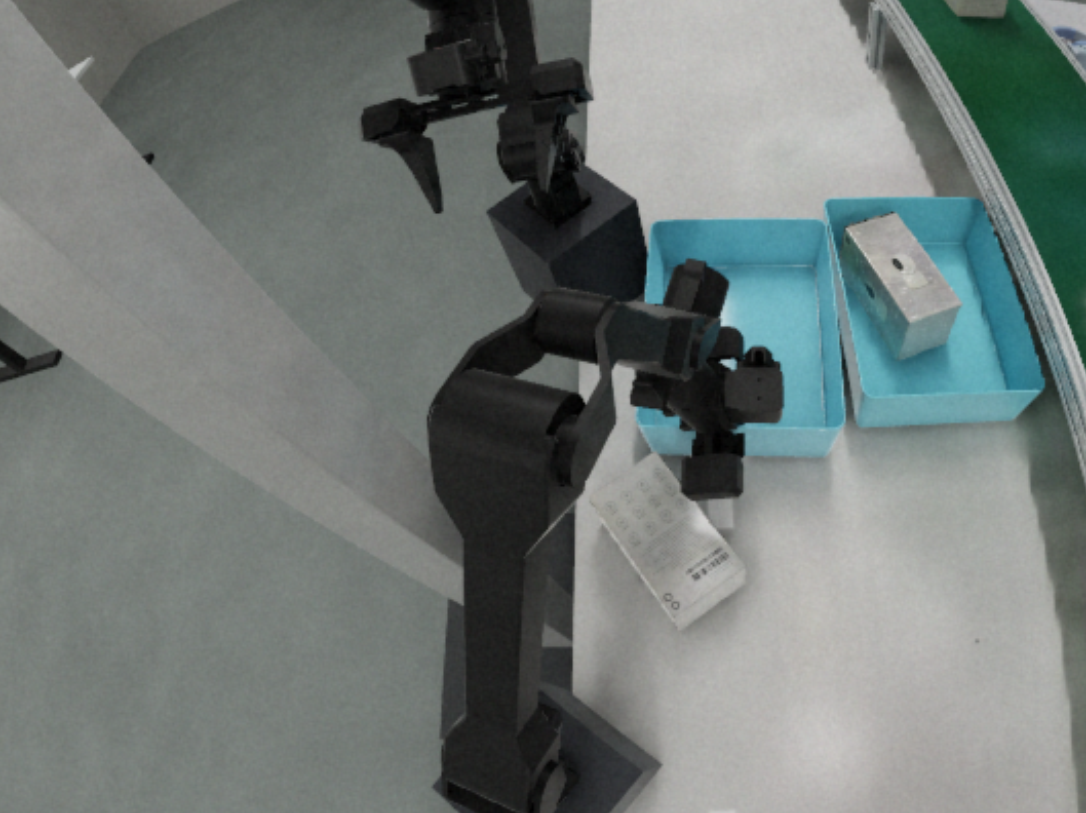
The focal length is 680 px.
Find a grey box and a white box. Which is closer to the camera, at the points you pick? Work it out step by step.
Grey box: pixel (871, 245), depth ≈ 80.7 cm
White box: pixel (680, 569), depth ≈ 70.7 cm
Compare the depths: 70.7 < 80.7
Answer: white box
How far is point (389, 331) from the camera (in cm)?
203.0
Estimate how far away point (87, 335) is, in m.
0.356
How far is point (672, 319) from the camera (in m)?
0.504
